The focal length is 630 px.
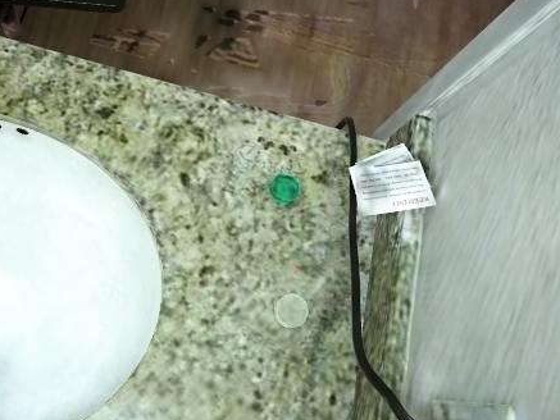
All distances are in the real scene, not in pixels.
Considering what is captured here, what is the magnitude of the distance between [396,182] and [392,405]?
25.3 cm

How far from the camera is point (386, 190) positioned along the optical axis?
2.110ft

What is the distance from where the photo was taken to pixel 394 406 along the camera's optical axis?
18.41 inches

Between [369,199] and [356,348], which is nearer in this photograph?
[356,348]

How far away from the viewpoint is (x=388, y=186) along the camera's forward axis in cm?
64.5

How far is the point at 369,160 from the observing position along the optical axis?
65.6 cm

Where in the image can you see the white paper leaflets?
(373, 185)

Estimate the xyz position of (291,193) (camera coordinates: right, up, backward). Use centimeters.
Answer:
(1.3, 1.9, -72.7)

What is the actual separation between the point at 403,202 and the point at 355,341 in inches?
7.10

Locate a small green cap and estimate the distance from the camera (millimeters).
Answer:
(285, 188), 726 millimeters

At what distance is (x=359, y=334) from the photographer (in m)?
0.52

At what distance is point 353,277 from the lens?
0.57 meters

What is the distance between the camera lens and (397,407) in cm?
46.7

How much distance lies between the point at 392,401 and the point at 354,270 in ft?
0.46

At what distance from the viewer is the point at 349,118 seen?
776 mm

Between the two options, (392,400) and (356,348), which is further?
(356,348)

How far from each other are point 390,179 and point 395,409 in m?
0.26

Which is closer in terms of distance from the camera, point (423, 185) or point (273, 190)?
point (423, 185)

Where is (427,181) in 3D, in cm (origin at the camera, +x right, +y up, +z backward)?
(15.3, 3.0, -65.9)
